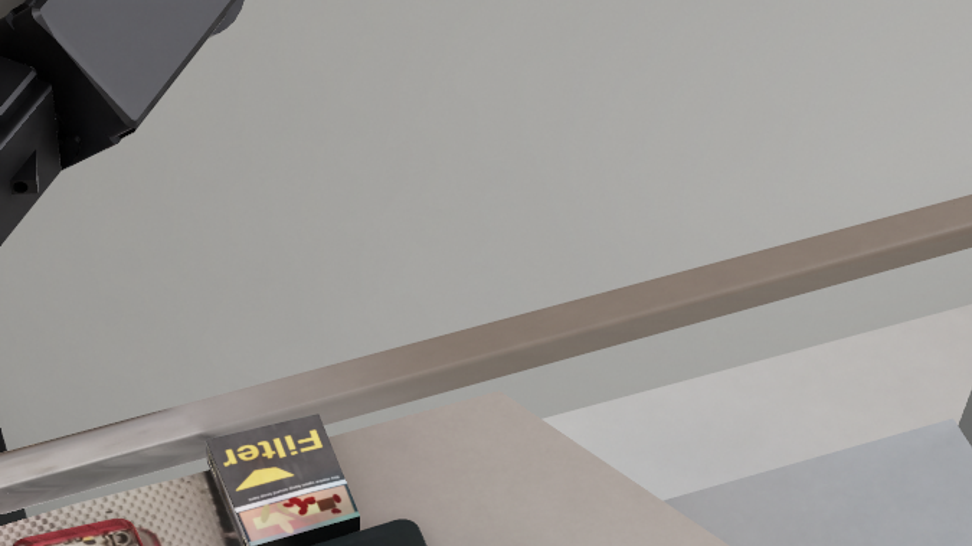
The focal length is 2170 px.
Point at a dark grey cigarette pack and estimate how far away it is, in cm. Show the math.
Location: (280, 474)
Edges: (226, 507), (338, 463)
Size in pixels = sqrt((338 - 226)^2 + (507 - 463)^2) = 120 px
Physical size: about 7.3 cm
Depth = focal length * physical size / size in pixels = 2170 * 7.3 / 120 = 132.0 cm
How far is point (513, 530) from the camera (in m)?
1.335
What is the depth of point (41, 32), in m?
1.106
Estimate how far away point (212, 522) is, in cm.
132.0
